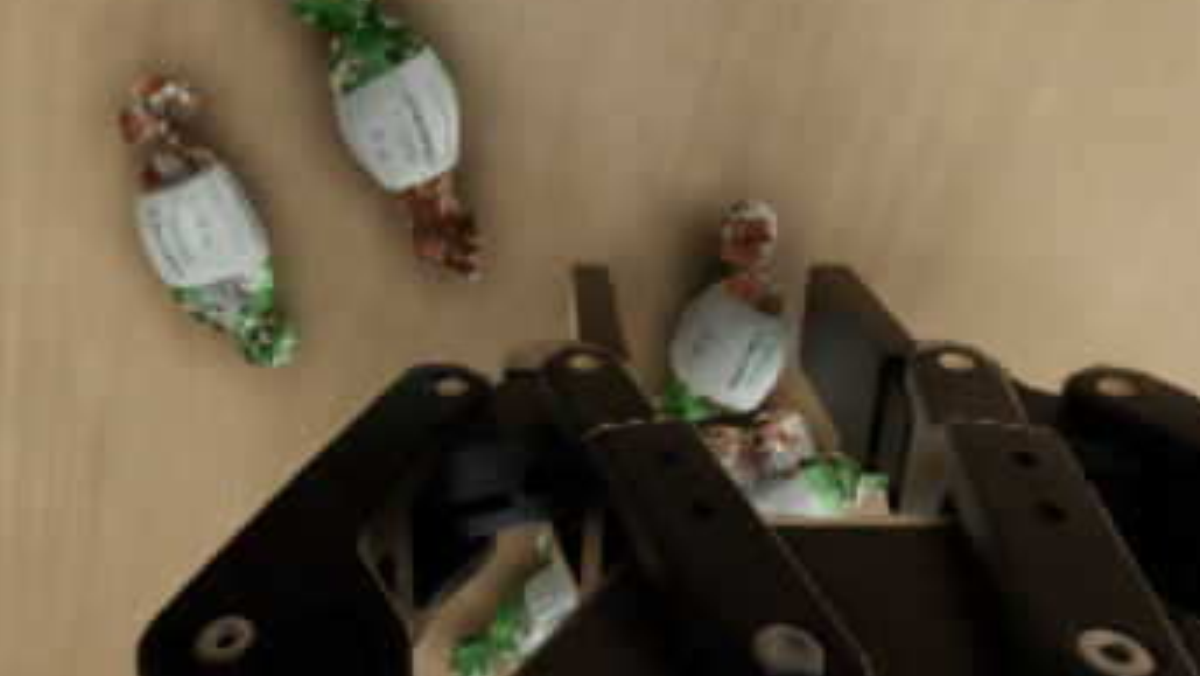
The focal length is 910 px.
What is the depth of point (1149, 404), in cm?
11.5
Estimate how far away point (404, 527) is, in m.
0.104
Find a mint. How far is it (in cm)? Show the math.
Position in the image: (746, 330)
Edge pixels: (708, 416), (774, 217)
Span in pixels = sqrt((774 - 708)^2 + (416 - 217)^2) = 210 px
Actual span ≈ 4.2 cm
Depth = focal length * actual span / span in pixels = 910 * 4.2 / 210 = 18.2 cm
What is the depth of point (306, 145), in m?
0.176
